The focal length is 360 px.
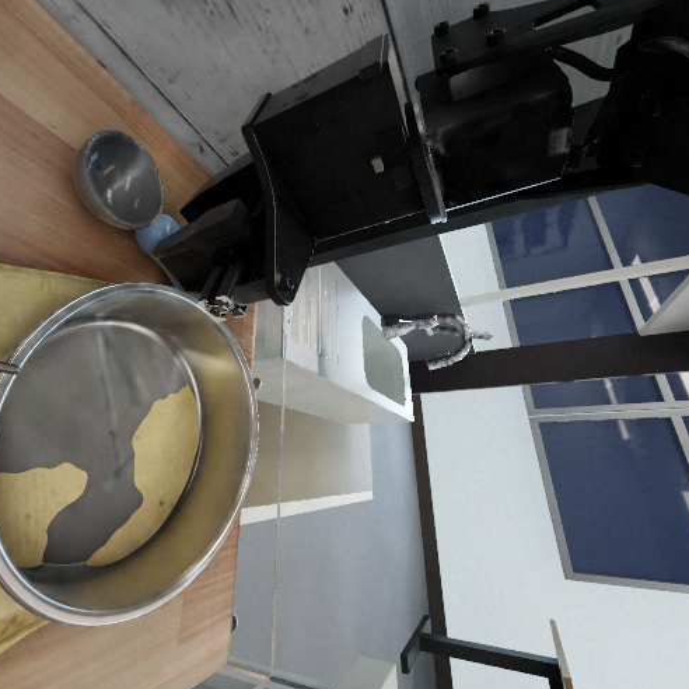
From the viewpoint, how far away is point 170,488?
0.143 m

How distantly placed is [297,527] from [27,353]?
125.0 centimetres

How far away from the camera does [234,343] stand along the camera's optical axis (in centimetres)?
15.0

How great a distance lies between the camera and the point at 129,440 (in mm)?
129

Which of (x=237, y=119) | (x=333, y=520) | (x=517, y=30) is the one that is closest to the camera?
(x=517, y=30)

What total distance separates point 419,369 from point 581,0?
56.3cm

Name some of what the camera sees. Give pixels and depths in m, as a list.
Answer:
- silver metal pan [137, 360]: 0.135 m

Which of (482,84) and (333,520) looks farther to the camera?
(333,520)

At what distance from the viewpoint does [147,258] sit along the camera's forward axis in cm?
15.1

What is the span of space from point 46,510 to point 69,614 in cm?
3.3

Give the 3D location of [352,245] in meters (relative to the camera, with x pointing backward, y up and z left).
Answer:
(-0.200, 0.058, -0.003)

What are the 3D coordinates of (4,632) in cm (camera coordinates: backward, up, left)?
(-9.4, -7.6, 9.1)

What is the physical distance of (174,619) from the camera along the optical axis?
0.147 m

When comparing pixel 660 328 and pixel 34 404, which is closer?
pixel 34 404

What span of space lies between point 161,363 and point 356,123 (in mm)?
118

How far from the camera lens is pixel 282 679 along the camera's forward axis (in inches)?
16.86

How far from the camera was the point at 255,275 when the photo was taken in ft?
0.389

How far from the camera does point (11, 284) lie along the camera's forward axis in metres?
0.097
